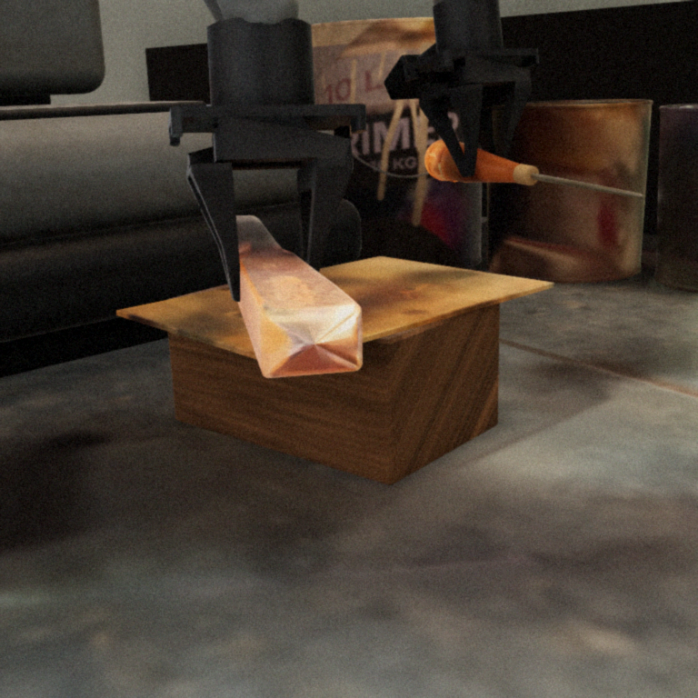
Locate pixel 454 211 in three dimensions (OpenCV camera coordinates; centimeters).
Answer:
(12.0, -15.6, 105.3)

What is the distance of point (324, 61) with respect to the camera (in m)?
1.025

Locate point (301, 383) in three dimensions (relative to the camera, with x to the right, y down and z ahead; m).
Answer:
(-0.028, 0.020, 0.537)

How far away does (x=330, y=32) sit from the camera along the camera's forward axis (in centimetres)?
100.9

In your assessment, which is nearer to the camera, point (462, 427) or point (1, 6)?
point (462, 427)

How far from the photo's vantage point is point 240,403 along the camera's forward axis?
57.5cm

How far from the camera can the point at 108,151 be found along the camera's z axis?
0.690m

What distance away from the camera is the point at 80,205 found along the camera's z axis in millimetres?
682

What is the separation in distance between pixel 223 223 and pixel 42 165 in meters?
0.235

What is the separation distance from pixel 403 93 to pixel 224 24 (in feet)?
1.378

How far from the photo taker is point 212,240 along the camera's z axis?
75.8 cm

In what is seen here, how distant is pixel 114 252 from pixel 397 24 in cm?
44.8

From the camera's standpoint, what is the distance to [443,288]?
591 millimetres

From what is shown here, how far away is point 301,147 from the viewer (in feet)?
1.583

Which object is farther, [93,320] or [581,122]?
[581,122]

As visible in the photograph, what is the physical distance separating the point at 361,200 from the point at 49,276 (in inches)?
17.85

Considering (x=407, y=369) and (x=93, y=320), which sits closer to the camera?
(x=407, y=369)
